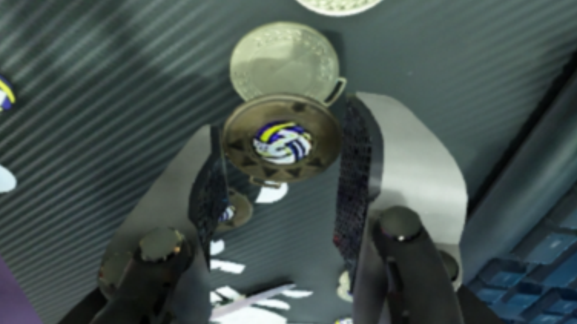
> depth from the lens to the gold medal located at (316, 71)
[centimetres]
In this image, the depth of the gold medal located at (316, 71) is roughly 14.3 centimetres.
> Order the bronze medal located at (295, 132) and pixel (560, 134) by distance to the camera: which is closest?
Between the bronze medal located at (295, 132) and pixel (560, 134), the one that comes first in depth is the bronze medal located at (295, 132).
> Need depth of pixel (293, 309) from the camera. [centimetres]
The distance from the camera to pixel (293, 309) is 28.9 centimetres.
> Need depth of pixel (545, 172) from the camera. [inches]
In this image, the depth of pixel (545, 172) is roughly 6.7 inches.
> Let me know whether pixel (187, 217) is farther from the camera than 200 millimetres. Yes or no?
No
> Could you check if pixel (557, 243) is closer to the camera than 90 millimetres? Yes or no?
No
